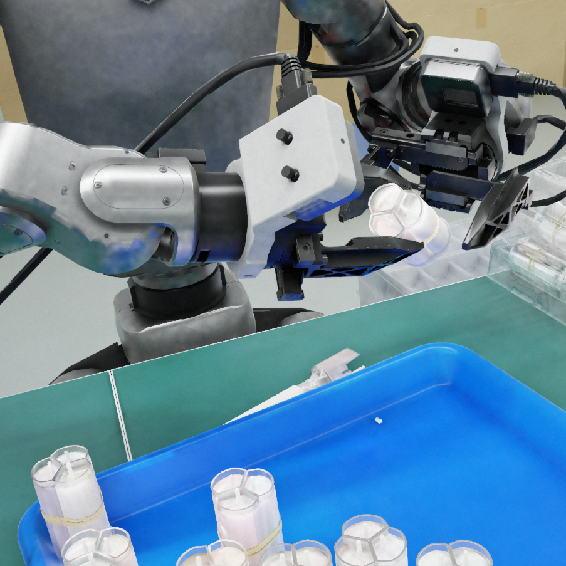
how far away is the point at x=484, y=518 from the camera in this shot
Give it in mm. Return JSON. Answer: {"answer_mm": 462}
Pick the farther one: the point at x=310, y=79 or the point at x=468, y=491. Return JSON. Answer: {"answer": "point at x=468, y=491"}
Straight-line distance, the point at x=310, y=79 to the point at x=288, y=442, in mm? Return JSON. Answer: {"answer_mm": 259}
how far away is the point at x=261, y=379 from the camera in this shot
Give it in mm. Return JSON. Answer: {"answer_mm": 631}
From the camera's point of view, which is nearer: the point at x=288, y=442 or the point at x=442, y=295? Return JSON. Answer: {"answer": "point at x=288, y=442"}
